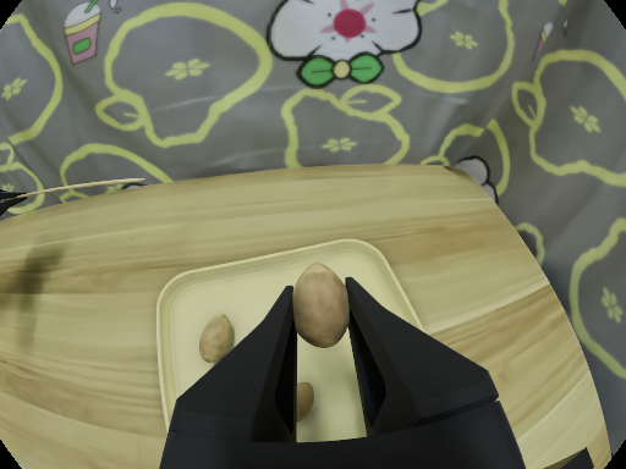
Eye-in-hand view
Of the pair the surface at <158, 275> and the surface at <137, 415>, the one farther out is the surface at <158, 275>.
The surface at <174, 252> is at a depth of 25.2cm.
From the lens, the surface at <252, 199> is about 31.1cm away.
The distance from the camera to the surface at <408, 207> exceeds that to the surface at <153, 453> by 19.8cm.
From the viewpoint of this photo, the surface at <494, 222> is 31.3cm away.
